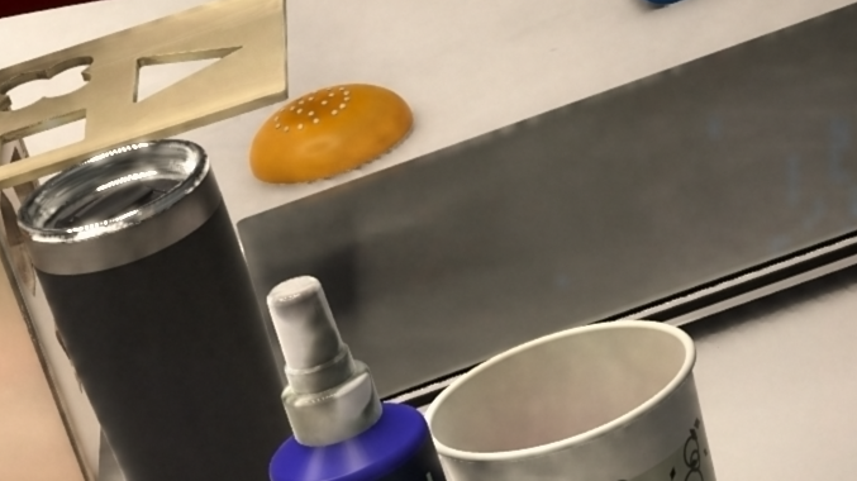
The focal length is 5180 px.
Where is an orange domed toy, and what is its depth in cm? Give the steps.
Pixel: (327, 119)
Endpoints: (249, 157), (407, 105)
Apparent size = √((407 − 249)² + (157 − 105)²) = 166 px
Physical size ≈ 7.1 cm
Distance = focal length × physical size / apparent size = 5180 × 7.1 / 166 = 221.6 cm
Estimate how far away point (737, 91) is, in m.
2.043
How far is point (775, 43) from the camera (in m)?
2.079
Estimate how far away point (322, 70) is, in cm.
229.5
